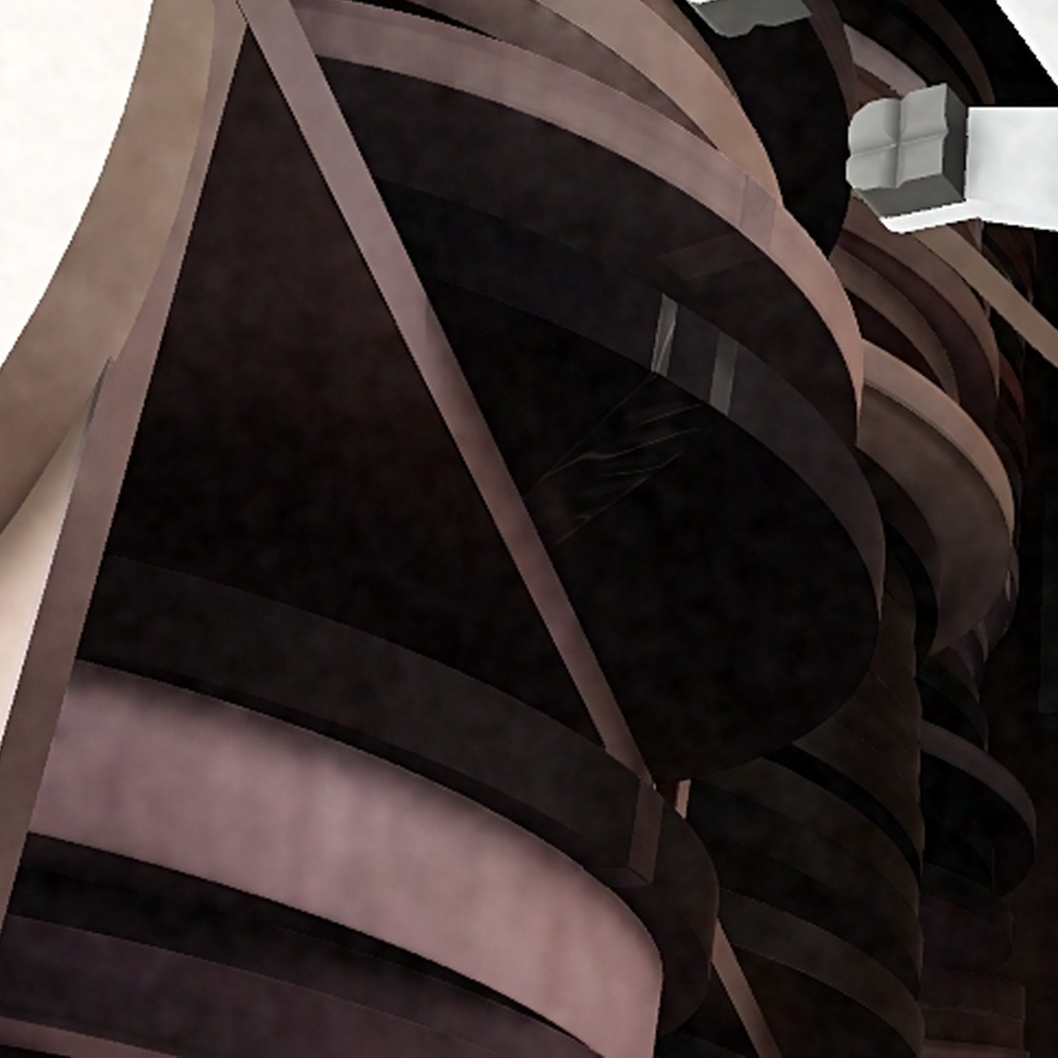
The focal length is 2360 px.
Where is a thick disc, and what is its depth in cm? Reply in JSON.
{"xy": [390, 875], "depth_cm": 55.6}
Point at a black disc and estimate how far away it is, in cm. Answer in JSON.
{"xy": [442, 713], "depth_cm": 56.5}
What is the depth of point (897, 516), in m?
1.177
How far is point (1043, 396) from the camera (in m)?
2.174
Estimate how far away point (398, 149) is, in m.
0.670
